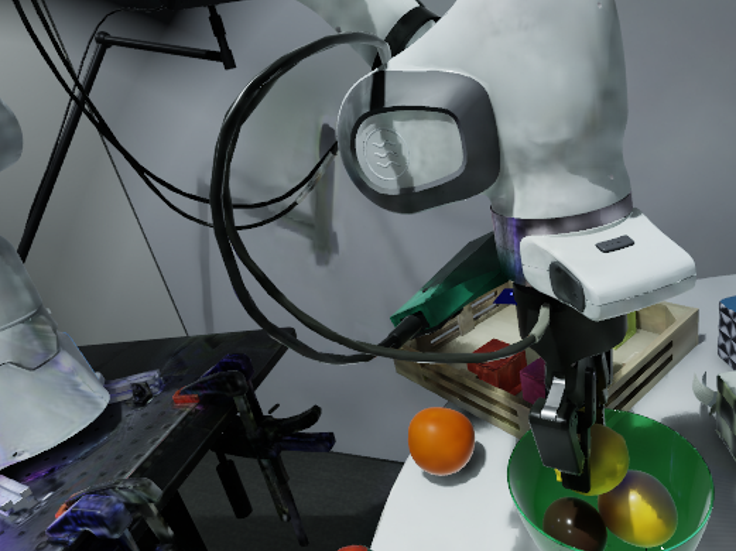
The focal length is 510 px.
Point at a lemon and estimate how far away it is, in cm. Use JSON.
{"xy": [610, 445], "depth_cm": 39.4}
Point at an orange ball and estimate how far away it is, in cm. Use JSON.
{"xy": [447, 430], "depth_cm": 51.2}
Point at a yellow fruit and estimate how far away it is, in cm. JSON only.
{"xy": [622, 513], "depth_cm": 40.1}
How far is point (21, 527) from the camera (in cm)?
49.6
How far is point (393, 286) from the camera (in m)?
1.338
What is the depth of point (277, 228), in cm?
140.6
